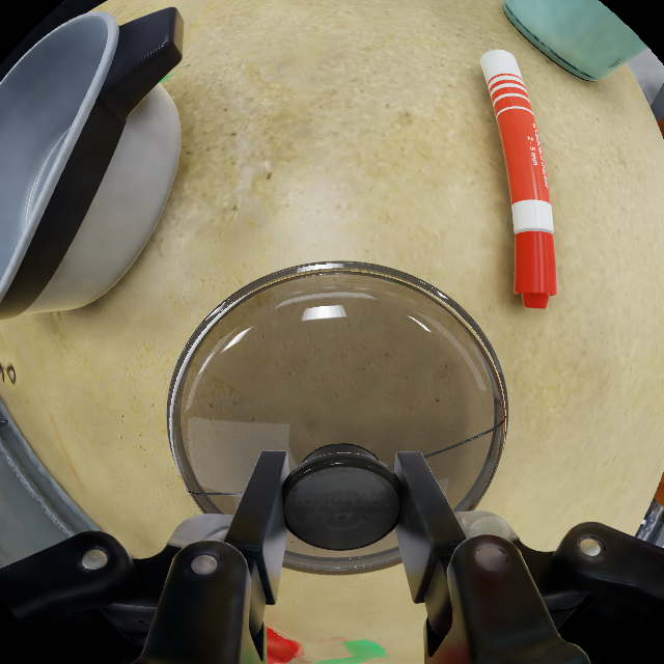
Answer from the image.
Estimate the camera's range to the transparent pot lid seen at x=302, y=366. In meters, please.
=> About 0.074 m from the camera.
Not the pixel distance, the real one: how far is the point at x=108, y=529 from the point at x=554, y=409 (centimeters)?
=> approx 26.2 cm
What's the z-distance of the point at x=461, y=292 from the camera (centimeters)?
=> It's roughly 10.2 cm from the lens.
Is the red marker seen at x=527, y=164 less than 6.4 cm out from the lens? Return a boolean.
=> false
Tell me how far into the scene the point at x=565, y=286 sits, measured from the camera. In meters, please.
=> Close to 0.102 m.
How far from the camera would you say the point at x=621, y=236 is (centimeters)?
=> Roughly 9.8 cm from the viewpoint.
